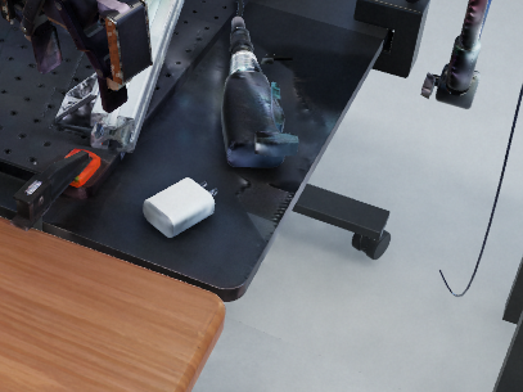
At full length, the white charger near <180, 210> measures close to 5.4 cm.
Measured from the camera, the white charger near <180, 210> is 83.8 cm away.
Edge to edge, the white charger near <180, 210> spans 3.8 cm.
